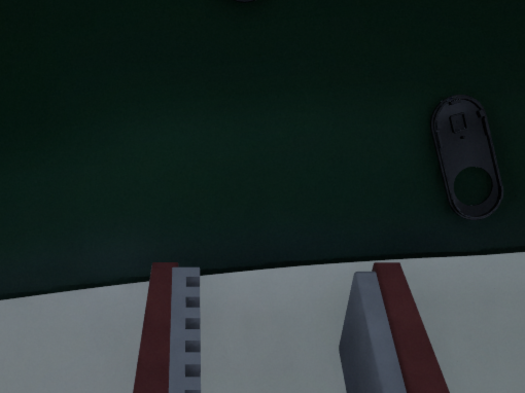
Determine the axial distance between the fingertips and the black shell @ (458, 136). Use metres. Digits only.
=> 0.082
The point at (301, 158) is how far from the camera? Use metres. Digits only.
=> 0.194
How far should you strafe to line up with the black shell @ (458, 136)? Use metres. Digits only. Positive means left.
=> -0.056
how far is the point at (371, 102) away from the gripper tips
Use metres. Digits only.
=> 0.096
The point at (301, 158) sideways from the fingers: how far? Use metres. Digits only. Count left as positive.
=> -0.016
